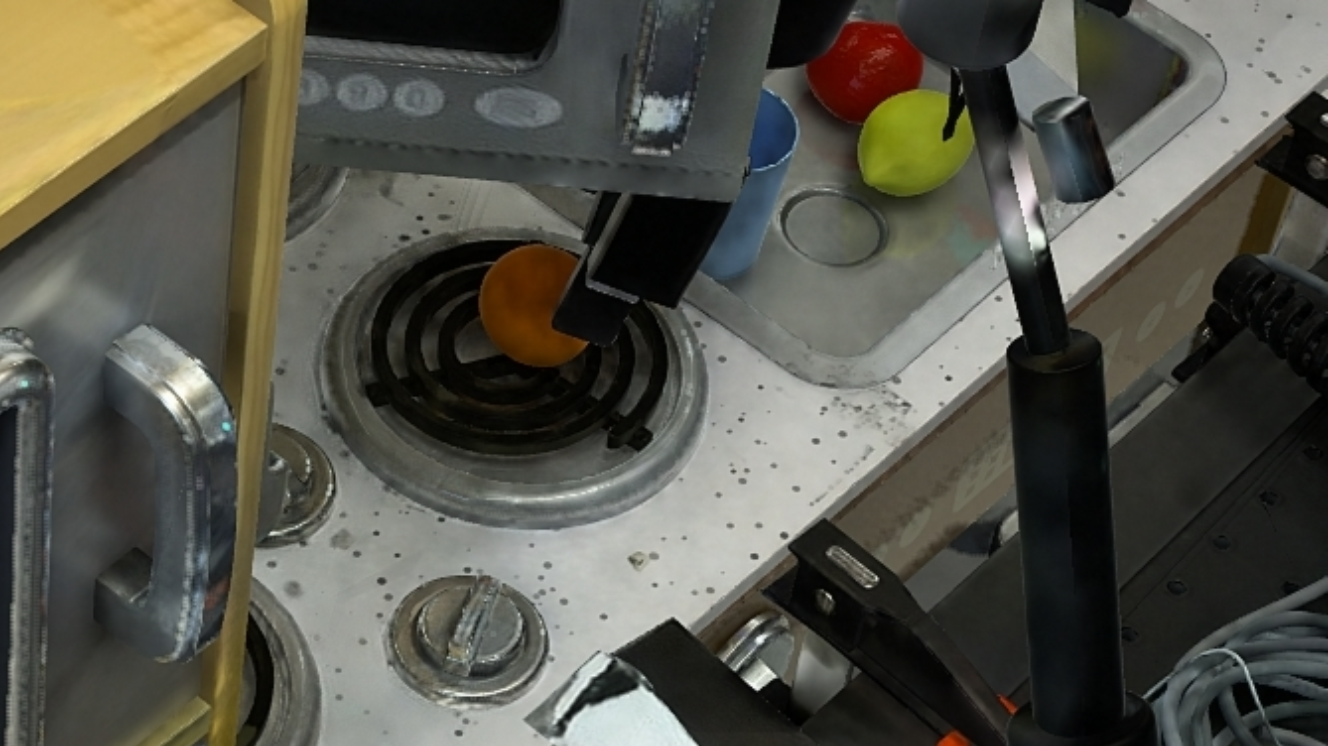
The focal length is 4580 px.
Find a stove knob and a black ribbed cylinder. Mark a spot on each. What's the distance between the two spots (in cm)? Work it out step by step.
Stove knob: pixel (451, 641), depth ≈ 149.2 cm
Black ribbed cylinder: pixel (1309, 332), depth ≈ 139.9 cm
Gap across the image ≈ 28.2 cm
Depth gap = 149.2 - 139.9 = 9.3 cm
Distance = √(gap across the image² + depth gap²) = √(28.2² + 9.3²) = 29.7 cm
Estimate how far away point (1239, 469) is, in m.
1.416
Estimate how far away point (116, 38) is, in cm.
105.4
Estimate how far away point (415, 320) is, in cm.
158.4
